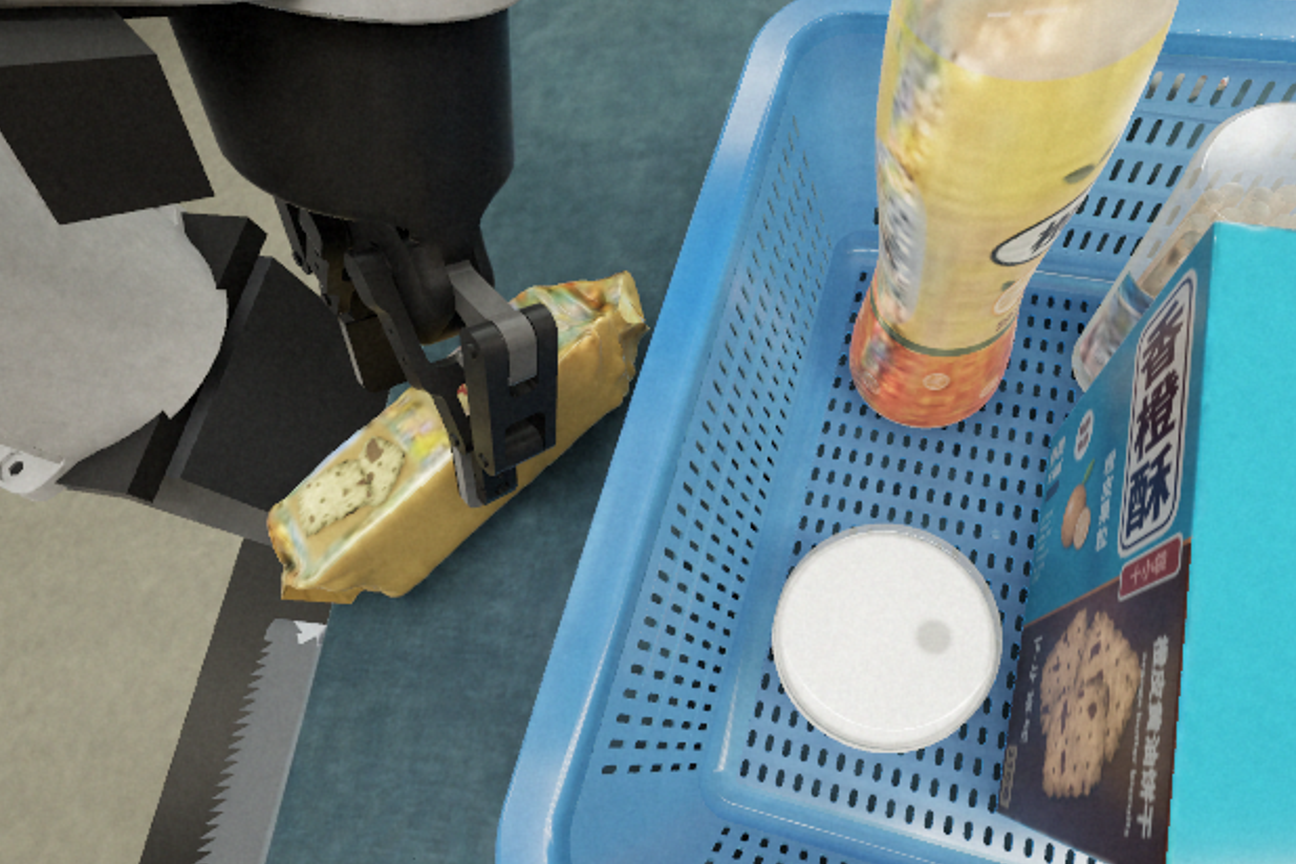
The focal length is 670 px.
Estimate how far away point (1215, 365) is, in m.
0.160
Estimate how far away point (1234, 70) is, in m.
0.238
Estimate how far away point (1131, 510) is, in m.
0.188
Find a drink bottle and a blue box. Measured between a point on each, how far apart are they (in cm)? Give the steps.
Drink bottle: pixel (1049, 3), depth ≈ 13.4 cm
Blue box: pixel (1273, 479), depth ≈ 15.0 cm
Difference in the image plane ≈ 11.1 cm
Depth difference = 15.0 - 13.4 = 1.6 cm
Total distance = sqrt(difference in the image plane^2 + depth difference^2) = sqrt(11.1^2 + 1.6^2) = 11.2 cm
